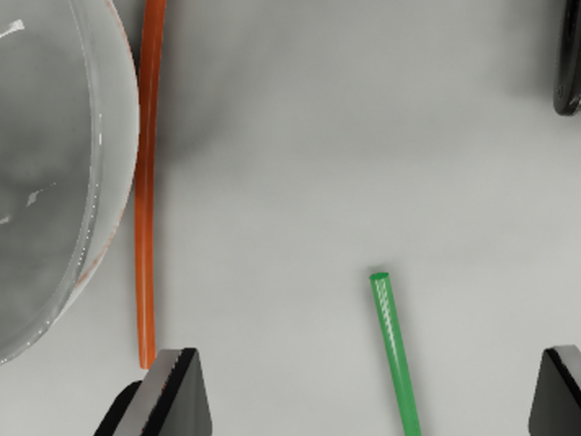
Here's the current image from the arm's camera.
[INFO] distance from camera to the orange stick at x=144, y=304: 20.8 cm.
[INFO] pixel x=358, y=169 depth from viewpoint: 19.1 cm.
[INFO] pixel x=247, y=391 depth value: 22.2 cm.
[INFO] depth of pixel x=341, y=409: 21.9 cm.
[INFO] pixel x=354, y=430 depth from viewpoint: 22.1 cm.
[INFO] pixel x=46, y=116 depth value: 19.4 cm.
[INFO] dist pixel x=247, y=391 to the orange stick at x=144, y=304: 6.0 cm.
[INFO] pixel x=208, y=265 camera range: 20.9 cm.
